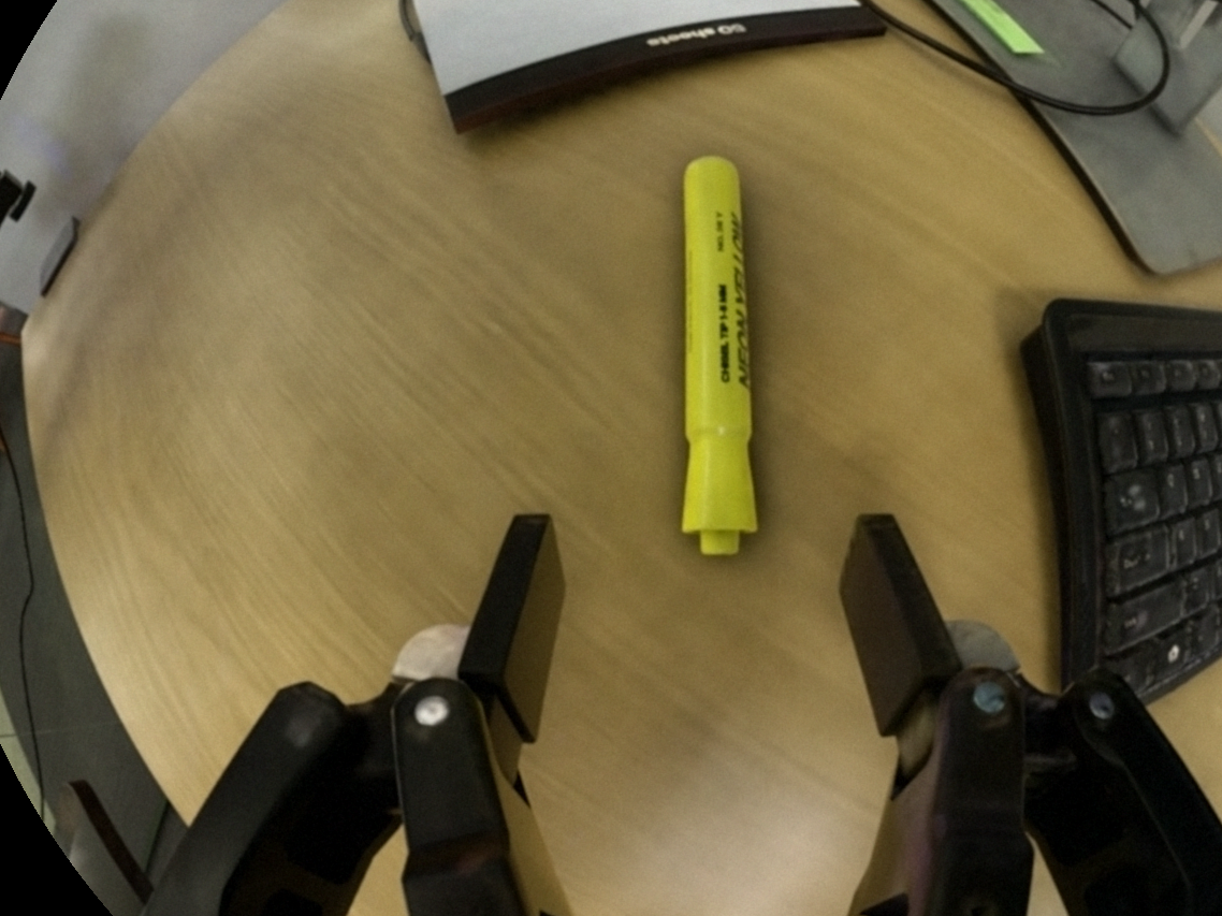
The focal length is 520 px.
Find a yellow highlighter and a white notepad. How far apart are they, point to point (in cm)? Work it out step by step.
Yellow highlighter: pixel (707, 386), depth ≈ 13.0 cm
White notepad: pixel (615, 3), depth ≈ 18.8 cm
Gap across the image ≈ 19.3 cm
Depth gap = 18.8 − 13.0 = 5.8 cm
Distance = √(gap across the image² + depth gap²) = √(19.3² + 5.8²) = 20.2 cm
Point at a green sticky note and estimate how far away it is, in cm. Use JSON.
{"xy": [1018, 40], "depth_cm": 19.0}
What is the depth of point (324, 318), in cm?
15.8
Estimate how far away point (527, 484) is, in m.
0.142
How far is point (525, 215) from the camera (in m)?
0.167
